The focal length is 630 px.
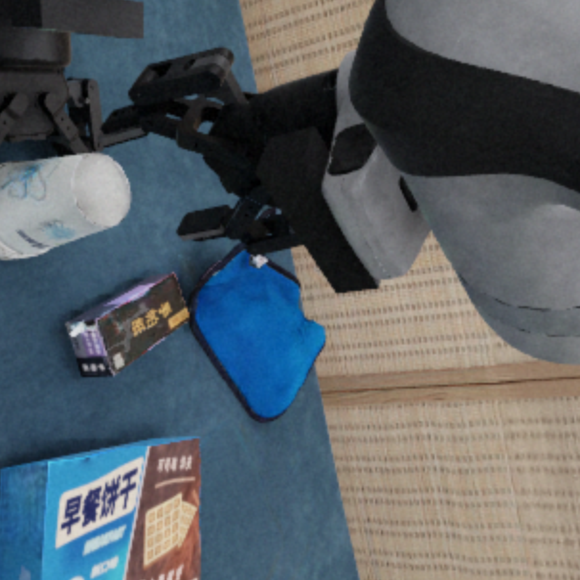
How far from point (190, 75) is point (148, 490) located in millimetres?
339

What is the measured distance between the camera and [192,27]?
711 mm

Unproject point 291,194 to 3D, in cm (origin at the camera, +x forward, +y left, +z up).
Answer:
(28.7, -0.1, 4.4)

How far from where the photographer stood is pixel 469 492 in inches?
46.26

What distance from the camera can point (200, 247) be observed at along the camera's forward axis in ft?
2.259

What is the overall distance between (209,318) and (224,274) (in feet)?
0.193

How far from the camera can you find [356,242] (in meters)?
0.287

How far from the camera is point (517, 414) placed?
1.103 meters

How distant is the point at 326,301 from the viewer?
4.020ft

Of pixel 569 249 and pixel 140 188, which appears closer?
pixel 569 249

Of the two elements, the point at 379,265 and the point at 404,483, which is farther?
the point at 404,483

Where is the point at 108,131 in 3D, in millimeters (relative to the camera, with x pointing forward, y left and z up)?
(383, 111, 98)

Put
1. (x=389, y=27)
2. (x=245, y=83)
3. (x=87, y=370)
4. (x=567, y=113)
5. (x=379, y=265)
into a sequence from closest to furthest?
(x=567, y=113) < (x=389, y=27) < (x=379, y=265) < (x=87, y=370) < (x=245, y=83)

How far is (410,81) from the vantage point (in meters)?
0.161

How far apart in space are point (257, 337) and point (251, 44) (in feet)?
2.219

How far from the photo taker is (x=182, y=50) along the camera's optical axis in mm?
692

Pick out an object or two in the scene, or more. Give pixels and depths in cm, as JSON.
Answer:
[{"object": "small black box", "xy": [152, 307], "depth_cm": 57.0}, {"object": "blue cloth", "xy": [255, 353], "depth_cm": 72.0}]

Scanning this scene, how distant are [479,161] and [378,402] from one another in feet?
3.596
